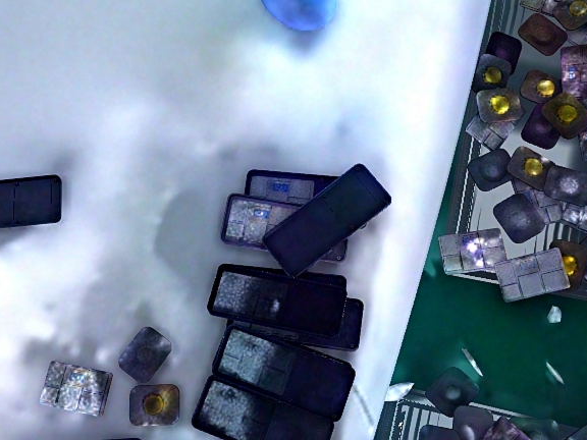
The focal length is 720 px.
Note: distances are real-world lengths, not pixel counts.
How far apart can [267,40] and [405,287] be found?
312mm

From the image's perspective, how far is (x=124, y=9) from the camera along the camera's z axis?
82.0 centimetres

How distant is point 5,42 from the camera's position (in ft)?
2.674

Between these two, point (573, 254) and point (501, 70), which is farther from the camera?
point (501, 70)

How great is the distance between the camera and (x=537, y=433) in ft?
2.279

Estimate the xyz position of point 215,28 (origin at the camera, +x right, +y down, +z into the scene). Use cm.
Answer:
(-8.7, -21.6, 80.7)

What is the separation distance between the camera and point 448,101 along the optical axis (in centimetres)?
76.5

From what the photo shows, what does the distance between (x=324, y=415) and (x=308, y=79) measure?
35.1cm

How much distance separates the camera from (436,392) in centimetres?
71.7

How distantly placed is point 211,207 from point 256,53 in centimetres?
18.3

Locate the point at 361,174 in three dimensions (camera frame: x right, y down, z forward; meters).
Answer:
(0.067, -0.045, 0.720)

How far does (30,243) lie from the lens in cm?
74.2

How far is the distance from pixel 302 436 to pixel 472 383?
0.183 metres

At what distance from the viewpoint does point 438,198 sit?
0.733 metres

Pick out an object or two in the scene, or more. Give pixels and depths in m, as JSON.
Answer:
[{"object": "yellow-domed grey plate", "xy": [483, 77], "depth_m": 0.809}, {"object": "board", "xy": [79, 385], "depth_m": 0.694}]

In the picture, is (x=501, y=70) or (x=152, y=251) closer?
(x=152, y=251)

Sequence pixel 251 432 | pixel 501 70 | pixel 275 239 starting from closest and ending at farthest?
pixel 251 432 < pixel 275 239 < pixel 501 70

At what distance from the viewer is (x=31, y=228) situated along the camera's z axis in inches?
29.40
